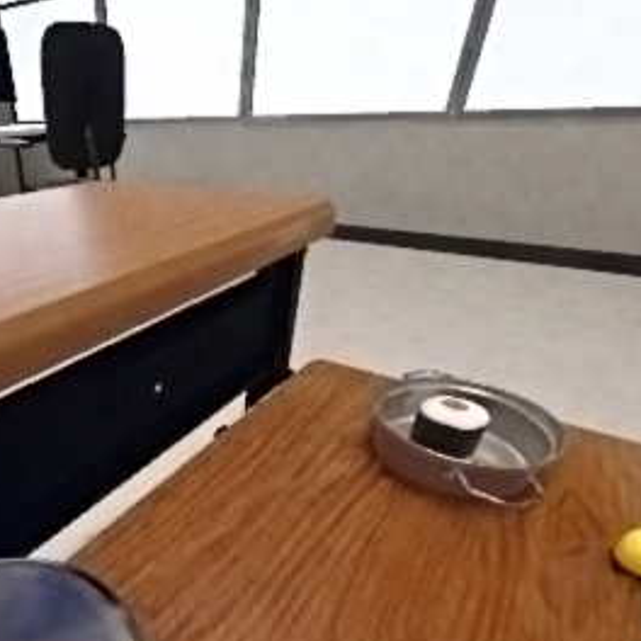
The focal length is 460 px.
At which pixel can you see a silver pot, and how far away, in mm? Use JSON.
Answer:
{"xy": [528, 426], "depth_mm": 343}

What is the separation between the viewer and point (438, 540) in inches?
10.15

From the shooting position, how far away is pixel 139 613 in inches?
6.65

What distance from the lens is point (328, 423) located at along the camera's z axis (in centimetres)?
35.1

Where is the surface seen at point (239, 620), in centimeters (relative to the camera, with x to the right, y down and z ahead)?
(-3.4, 13.3, 18.0)

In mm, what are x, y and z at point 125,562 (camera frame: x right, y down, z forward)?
(-96, 120, 193)

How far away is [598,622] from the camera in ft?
0.750

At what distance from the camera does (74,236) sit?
266 millimetres

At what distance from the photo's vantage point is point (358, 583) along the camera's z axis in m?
0.217

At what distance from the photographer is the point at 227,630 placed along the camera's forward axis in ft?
0.569

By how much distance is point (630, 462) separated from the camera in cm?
36.1
